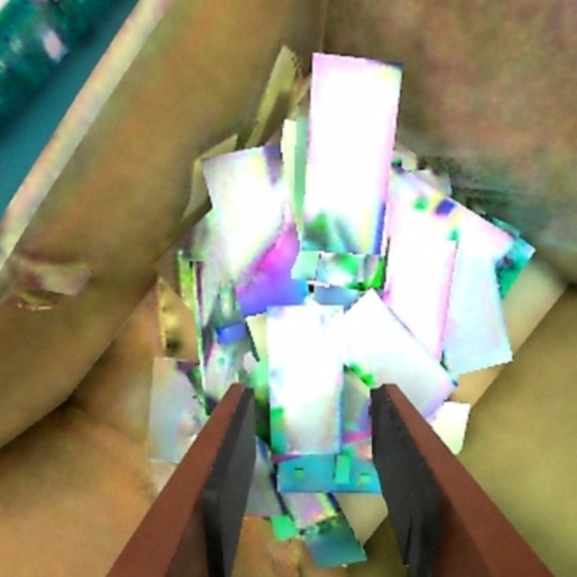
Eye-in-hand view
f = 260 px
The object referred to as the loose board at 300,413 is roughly 5.7 cm long.
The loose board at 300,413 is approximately 2.7 cm in width.
